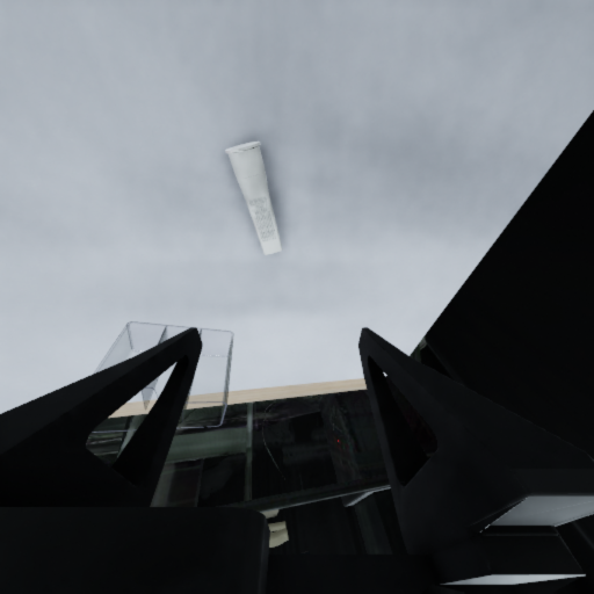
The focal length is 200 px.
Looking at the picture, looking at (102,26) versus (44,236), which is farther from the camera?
(44,236)

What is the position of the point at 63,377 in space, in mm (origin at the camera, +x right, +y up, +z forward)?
(-335, -116, 292)

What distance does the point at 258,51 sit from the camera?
5.24 inches

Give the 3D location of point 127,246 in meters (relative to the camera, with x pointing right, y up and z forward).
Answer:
(-0.163, 0.049, 0.196)

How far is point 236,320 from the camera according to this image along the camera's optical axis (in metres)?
0.28

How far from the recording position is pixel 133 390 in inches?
2.73

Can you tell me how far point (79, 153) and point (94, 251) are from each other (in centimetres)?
8.2

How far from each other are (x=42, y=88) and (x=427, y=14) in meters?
0.25

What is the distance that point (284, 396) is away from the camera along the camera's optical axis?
0.48 meters

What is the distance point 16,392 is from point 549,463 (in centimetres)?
53.3

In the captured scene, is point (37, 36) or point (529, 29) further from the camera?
point (529, 29)

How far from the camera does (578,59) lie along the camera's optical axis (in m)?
0.16

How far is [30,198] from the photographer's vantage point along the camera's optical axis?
0.16m

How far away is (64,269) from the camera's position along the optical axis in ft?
0.66

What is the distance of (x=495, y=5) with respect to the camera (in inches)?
5.33

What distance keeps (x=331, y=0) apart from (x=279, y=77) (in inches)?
1.86

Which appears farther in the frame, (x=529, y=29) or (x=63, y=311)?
(x=63, y=311)
